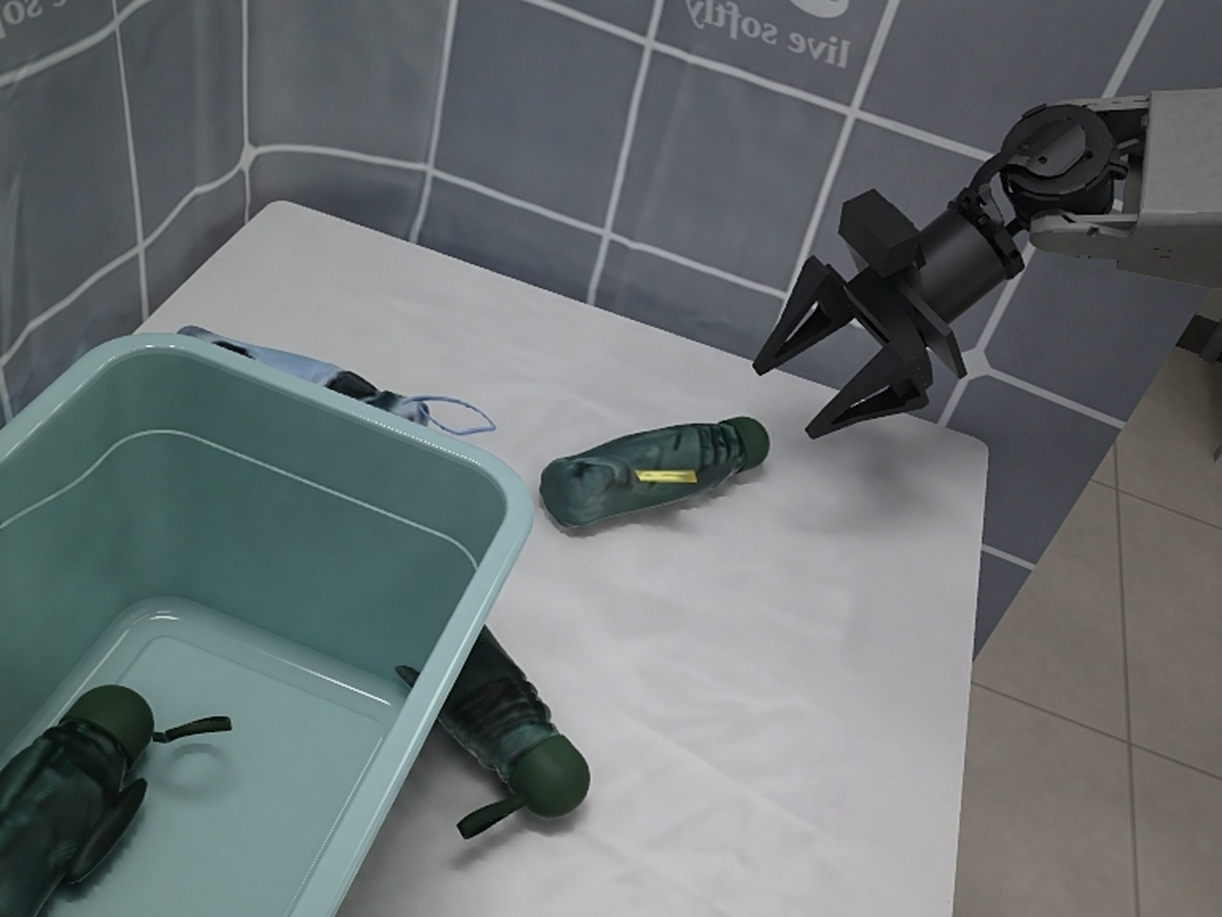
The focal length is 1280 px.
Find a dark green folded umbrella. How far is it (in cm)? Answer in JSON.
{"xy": [42, 815], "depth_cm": 55.8}
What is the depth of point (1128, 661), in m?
1.980
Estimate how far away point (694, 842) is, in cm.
68.5
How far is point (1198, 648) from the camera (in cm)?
204.2
